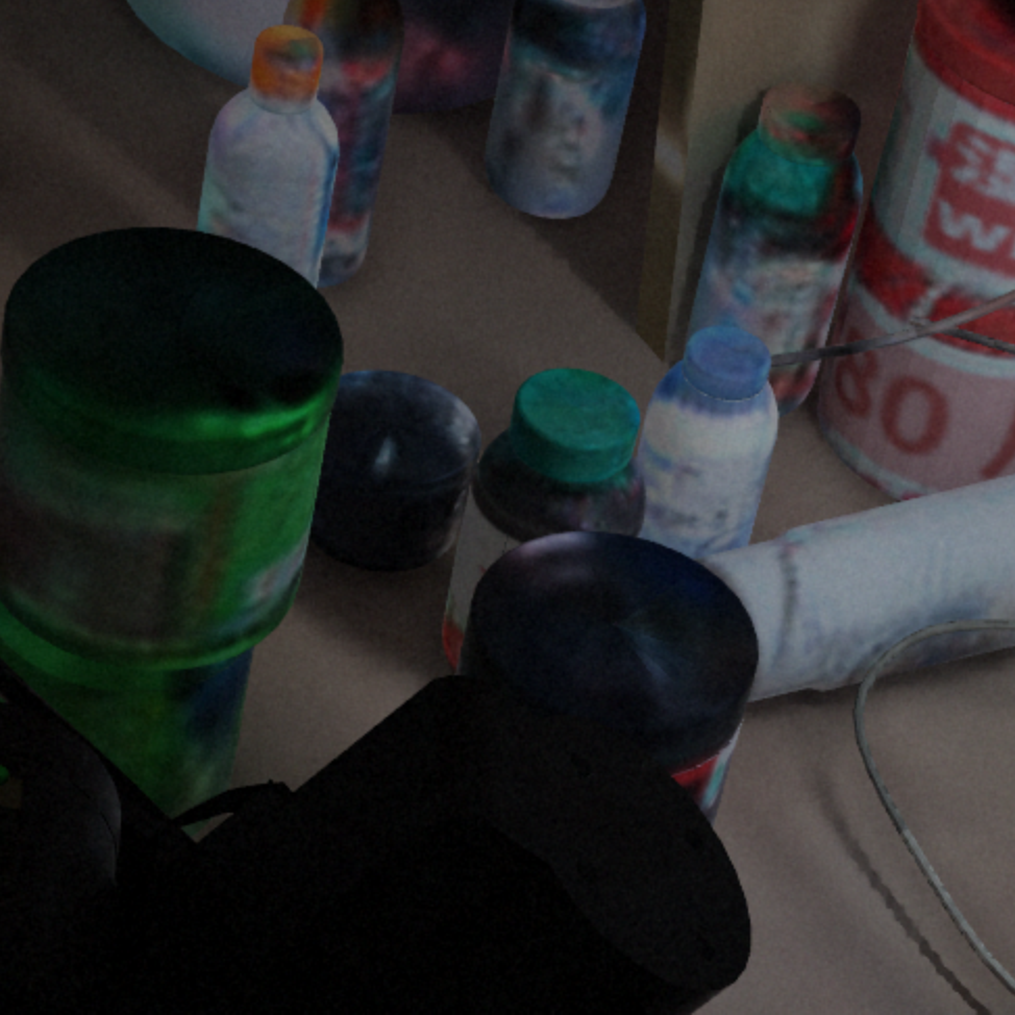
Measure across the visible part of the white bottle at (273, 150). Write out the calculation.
Physical size ≈ 4.3 cm
Endpoints: (208, 140), (337, 161)
Apparent size = √((337 − 208)² + (161 − 140)²) = 131 px
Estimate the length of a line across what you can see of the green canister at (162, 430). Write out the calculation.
Physical size ≈ 12.6 cm
Endpoints: (136, 668), (185, 229)
Apparent size = √((185 − 136)² + (668 − 229)²) = 442 px
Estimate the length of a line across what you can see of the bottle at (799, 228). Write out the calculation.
Physical size ≈ 4.7 cm
Endpoints: (717, 208), (852, 241)
Apparent size = √((852 − 717)² + (241 − 208)²) = 139 px
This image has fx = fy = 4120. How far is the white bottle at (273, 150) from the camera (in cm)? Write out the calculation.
Depth = focal length × physical size / apparent size = 4120 × 4.3 / 131 = 135.2 cm
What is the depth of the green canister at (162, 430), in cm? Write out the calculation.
Depth = focal length × physical size / apparent size = 4120 × 12.6 / 442 = 117.4 cm
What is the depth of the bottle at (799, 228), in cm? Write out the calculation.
Depth = focal length × physical size / apparent size = 4120 × 4.7 / 139 = 139.3 cm
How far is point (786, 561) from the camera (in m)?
1.30
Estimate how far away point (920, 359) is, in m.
1.39
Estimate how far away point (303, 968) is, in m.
0.71
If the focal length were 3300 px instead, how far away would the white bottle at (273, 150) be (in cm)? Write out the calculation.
Depth = focal length × physical size / apparent size = 3300 × 4.3 / 131 = 108.3 cm
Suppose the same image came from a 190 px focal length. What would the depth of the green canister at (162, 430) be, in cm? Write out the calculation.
Depth = focal length × physical size / apparent size = 190 × 12.6 / 442 = 5.4 cm
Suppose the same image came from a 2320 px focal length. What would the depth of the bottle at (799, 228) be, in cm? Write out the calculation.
Depth = focal length × physical size / apparent size = 2320 × 4.7 / 139 = 78.4 cm
